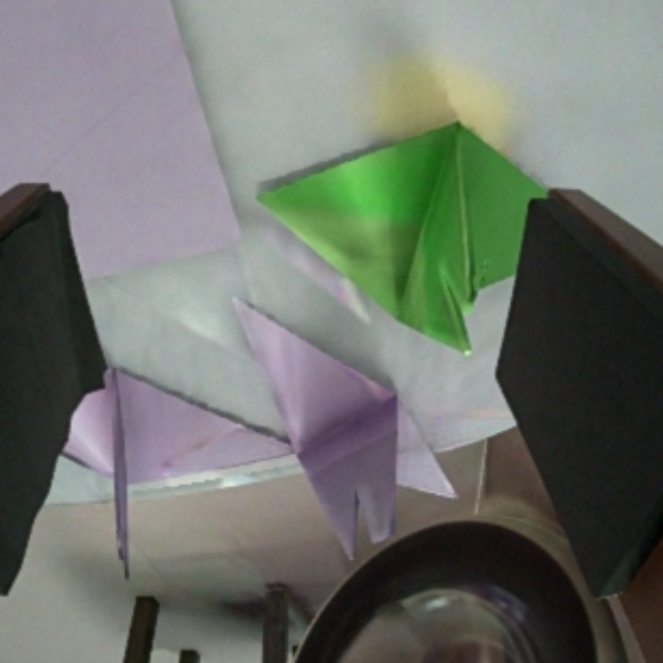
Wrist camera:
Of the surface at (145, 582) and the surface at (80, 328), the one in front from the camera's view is the surface at (80, 328).
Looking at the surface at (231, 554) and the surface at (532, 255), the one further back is the surface at (231, 554).
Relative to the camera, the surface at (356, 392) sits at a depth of 21.0 centimeters.
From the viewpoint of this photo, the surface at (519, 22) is 14.3 centimeters away.
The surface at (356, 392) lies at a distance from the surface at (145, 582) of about 115.6 centimeters.
